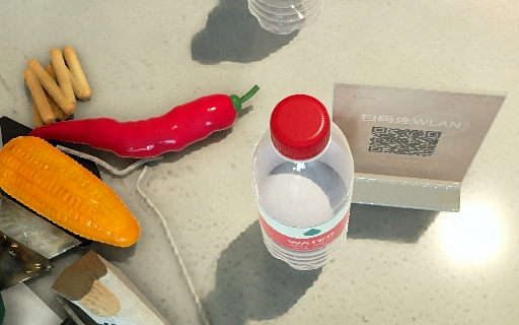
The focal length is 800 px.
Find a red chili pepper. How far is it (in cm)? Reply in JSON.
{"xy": [135, 134], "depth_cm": 60.3}
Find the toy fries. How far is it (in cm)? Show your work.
Location: (45, 86)
Edge pixels: (31, 95), (84, 73)
Size in pixels = √((84 - 31)² + (95 - 73)²) = 57 px
Actual size ≈ 4.5 cm
Depth = focal length · actual size / size in pixels = 800 · 4.5 / 57 = 63.2 cm
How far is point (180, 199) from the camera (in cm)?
61.3
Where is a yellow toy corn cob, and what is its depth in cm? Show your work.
Location: (35, 174)
Edge pixels: (52, 221), (86, 168)
Size in pixels = √((86 - 52)² + (221 - 168)²) = 63 px
Actual size ≈ 4.5 cm
Depth = focal length · actual size / size in pixels = 800 · 4.5 / 63 = 57.1 cm
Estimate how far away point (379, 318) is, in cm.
57.2
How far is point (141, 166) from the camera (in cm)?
62.5
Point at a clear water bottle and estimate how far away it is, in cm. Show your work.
Location: (296, 194)
Edge pixels: (254, 197), (351, 194)
Size in pixels = √((351 - 254)² + (197 - 194)²) = 97 px
Actual size ≈ 5.8 cm
Depth = focal length · actual size / size in pixels = 800 · 5.8 / 97 = 47.8 cm
